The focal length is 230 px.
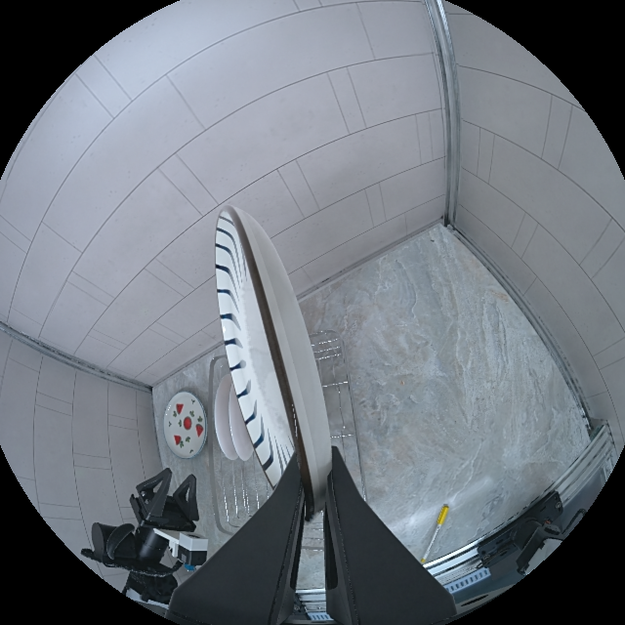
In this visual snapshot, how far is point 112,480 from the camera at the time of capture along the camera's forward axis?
1.243 ft

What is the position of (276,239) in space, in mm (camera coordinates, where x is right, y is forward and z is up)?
(-76, 481, 156)

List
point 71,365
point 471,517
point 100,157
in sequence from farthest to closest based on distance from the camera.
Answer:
point 71,365, point 471,517, point 100,157

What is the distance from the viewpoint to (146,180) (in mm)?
270

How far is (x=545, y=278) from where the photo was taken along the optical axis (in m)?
0.334

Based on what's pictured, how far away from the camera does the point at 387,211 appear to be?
20.23 inches

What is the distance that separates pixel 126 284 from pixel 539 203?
870mm

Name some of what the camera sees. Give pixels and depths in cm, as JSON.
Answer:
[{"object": "white plate", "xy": [281, 348], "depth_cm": 5.7}]

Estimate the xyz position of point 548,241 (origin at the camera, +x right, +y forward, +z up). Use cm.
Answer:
(47.7, 28.4, 14.3)

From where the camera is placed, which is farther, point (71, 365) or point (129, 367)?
point (129, 367)

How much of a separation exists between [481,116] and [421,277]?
1.335 ft

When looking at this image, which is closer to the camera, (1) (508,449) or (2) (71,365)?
(1) (508,449)

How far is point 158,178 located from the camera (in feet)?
0.913

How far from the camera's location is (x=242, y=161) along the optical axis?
32.0 centimetres

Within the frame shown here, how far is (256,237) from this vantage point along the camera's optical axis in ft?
0.240

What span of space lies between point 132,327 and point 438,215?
2.997 ft

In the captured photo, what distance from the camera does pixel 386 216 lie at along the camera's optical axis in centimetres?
52.5

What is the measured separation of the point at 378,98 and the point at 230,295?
419 mm
